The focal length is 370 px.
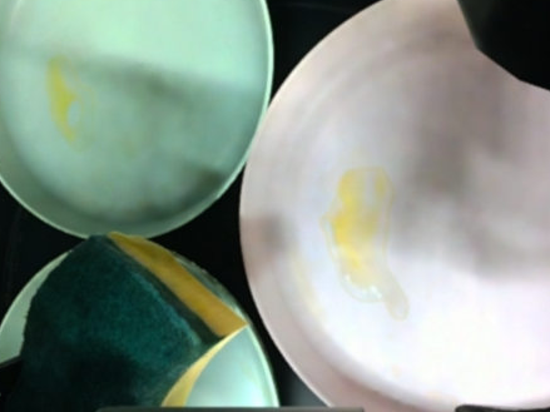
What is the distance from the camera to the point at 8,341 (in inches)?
9.14

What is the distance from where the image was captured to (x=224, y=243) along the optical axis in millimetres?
205

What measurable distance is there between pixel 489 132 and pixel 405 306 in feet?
0.27

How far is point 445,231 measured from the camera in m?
0.15

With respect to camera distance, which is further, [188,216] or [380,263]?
[188,216]

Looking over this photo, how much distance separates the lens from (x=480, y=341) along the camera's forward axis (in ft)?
0.47

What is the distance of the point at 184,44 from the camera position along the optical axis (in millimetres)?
205

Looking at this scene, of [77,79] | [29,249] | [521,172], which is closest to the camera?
[521,172]

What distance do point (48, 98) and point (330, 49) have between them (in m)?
0.17

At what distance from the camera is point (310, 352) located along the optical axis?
0.563ft

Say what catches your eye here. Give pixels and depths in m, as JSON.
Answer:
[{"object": "light plate", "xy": [145, 128], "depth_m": 0.217}]

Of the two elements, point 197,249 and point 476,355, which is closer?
point 476,355

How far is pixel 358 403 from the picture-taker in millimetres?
157

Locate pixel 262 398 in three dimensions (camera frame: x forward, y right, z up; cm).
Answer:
(18.6, -0.5, -9.6)

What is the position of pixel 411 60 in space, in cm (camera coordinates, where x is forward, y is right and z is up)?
(16.0, 6.2, 6.5)

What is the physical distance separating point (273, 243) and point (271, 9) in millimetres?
132

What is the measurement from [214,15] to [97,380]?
0.582ft

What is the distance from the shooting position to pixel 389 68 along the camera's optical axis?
0.17 m
